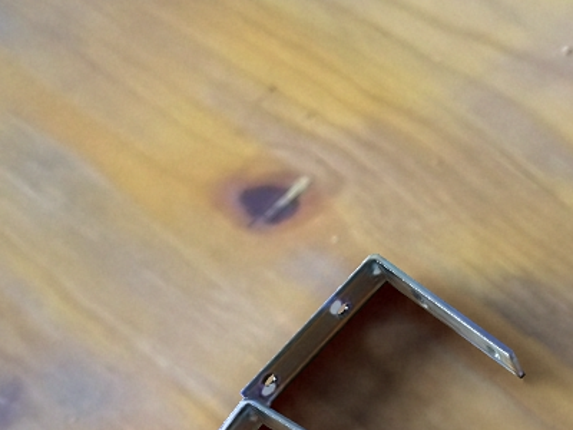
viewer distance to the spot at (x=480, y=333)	894 millimetres
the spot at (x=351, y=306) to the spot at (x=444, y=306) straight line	36 millimetres
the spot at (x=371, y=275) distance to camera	924 millimetres
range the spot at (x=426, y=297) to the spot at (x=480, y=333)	24 millimetres
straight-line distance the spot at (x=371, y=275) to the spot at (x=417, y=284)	20 millimetres
